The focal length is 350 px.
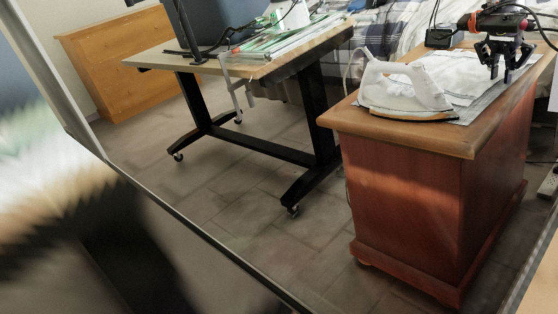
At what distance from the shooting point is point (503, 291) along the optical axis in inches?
42.25

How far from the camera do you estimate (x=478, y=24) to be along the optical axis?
30.18 inches

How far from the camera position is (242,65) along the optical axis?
4.240 feet

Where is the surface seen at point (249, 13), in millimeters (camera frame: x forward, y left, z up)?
(1543, 130, 640)

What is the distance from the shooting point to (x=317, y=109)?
4.888ft

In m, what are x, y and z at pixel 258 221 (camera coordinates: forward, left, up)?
(1.633, 0.099, -0.302)

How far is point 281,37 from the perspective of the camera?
52.58 inches

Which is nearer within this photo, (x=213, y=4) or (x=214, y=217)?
(x=213, y=4)

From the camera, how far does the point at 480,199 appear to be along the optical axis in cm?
95.9

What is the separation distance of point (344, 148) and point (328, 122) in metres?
0.110

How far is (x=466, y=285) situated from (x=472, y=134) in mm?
529

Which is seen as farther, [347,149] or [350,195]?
[350,195]

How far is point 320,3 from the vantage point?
149.5 centimetres

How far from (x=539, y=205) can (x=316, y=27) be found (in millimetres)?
1090

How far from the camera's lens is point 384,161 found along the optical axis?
3.080 feet

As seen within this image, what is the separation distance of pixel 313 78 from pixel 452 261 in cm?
84.2

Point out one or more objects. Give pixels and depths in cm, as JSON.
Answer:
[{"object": "power strip", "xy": [547, 185], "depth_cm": 134.9}, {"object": "clothes iron", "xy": [423, 109], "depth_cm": 81.2}]

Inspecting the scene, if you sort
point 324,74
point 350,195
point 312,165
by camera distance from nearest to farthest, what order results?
point 350,195 < point 312,165 < point 324,74
